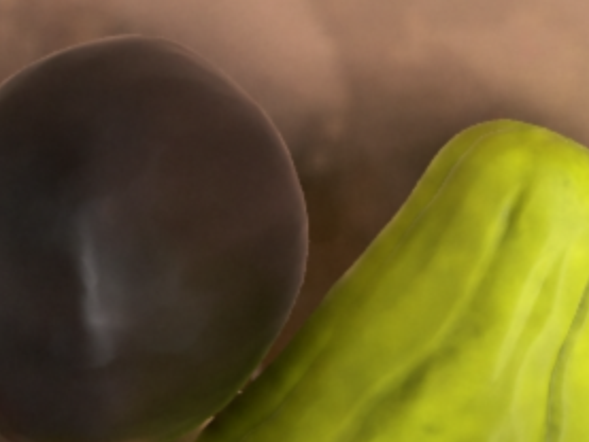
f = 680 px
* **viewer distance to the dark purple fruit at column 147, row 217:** 7 centimetres
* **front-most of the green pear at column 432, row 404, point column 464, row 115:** The green pear at column 432, row 404
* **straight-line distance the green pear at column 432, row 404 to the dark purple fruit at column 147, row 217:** 4 centimetres
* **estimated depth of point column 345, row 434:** 8 centimetres
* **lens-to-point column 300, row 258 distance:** 10 centimetres
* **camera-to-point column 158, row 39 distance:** 9 centimetres
